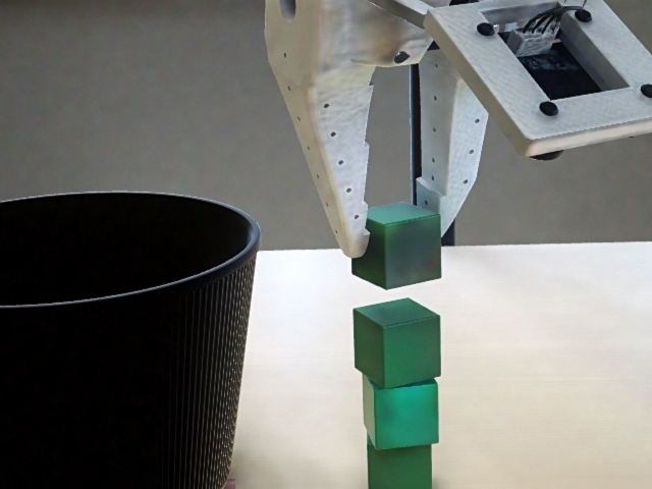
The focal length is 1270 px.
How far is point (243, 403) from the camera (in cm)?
48.1
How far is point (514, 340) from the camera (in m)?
0.534
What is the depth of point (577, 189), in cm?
129.9
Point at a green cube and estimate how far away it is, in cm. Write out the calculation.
Pixel: (396, 235)
Edge pixels: (366, 246), (441, 245)
Apparent size = √((441 - 366)² + (246 - 245)²) = 75 px
True size ≈ 2.2 cm
Distance = focal length × true size / apparent size = 1270 × 2.2 / 75 = 37.3 cm
